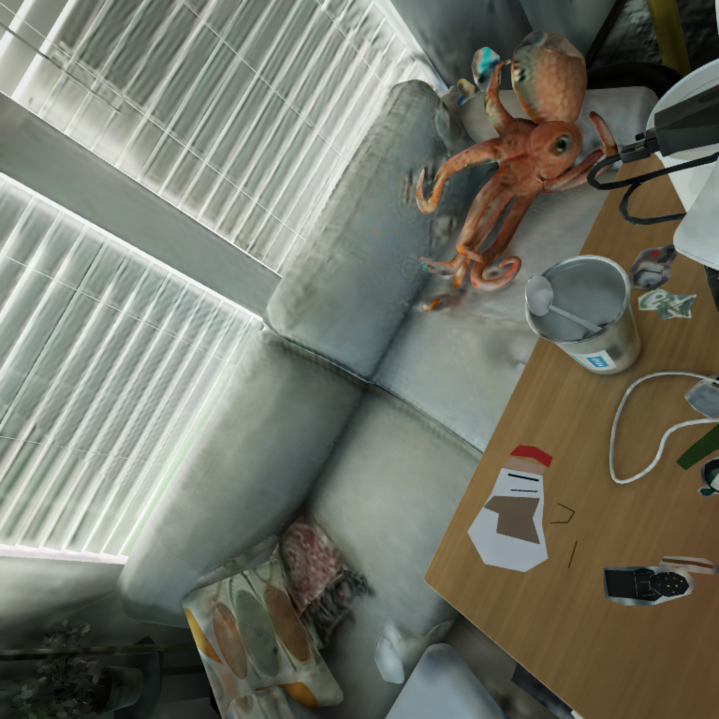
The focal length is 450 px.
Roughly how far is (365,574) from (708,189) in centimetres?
116.4

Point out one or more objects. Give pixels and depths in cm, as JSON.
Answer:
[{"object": "metal spoon", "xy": [541, 304], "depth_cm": 46.6}, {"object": "white cable", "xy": [658, 456], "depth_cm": 40.1}, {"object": "cushion", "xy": [278, 650], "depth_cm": 114.2}]

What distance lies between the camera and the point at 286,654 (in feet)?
3.71

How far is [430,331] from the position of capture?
1395 mm

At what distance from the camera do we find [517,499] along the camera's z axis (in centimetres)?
51.8

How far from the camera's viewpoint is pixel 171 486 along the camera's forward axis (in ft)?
4.46

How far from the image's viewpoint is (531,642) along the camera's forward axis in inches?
17.95

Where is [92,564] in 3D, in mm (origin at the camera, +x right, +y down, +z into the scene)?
(-795, 609, 1353)

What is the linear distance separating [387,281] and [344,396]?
0.39 m

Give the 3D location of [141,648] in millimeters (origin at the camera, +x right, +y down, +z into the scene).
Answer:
(-631, 837, 1319)

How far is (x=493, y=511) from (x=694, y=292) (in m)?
0.32

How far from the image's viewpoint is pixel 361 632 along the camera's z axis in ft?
3.75

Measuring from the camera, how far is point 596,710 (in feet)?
1.32

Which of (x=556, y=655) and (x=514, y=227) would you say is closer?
(x=556, y=655)

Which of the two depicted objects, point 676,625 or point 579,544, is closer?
point 676,625

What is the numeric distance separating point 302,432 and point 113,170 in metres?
0.85

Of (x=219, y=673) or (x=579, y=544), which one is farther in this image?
(x=219, y=673)

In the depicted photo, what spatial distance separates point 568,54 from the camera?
1.03m
